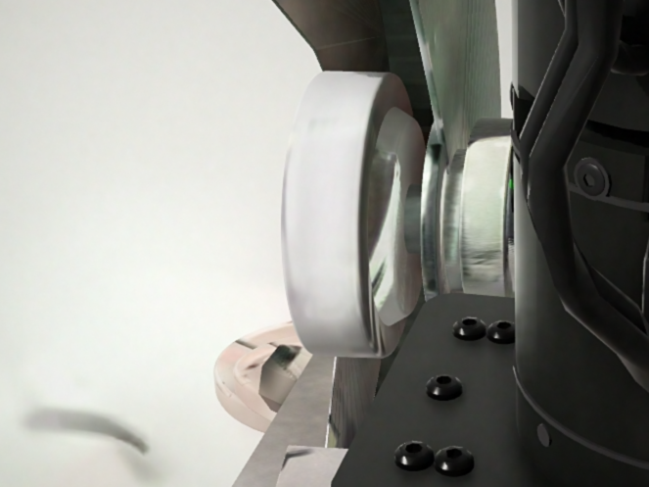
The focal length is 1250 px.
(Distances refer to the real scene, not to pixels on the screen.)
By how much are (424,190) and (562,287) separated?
0.276m

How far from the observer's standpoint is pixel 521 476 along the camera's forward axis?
179 millimetres

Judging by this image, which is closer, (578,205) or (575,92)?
(575,92)

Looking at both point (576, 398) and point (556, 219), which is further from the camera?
point (576, 398)

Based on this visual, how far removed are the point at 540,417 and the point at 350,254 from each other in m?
0.213

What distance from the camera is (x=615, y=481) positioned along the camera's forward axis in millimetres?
167

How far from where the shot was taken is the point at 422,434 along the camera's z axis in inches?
7.50

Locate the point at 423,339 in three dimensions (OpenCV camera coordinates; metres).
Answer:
(0.017, 0.017, 0.216)

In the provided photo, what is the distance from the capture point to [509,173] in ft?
1.290

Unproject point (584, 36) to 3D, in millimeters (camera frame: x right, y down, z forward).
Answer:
(22, -17, 105)

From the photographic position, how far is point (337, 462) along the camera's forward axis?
439 mm

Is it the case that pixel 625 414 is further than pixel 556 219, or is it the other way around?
pixel 625 414

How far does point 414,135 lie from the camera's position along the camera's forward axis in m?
0.432

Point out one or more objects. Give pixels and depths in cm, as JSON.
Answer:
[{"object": "white wheel", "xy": [344, 227], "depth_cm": 38.6}]

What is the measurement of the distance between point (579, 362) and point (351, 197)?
8.85 inches

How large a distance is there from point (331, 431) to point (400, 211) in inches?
3.61

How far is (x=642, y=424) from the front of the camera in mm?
160

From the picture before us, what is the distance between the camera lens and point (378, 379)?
525 mm
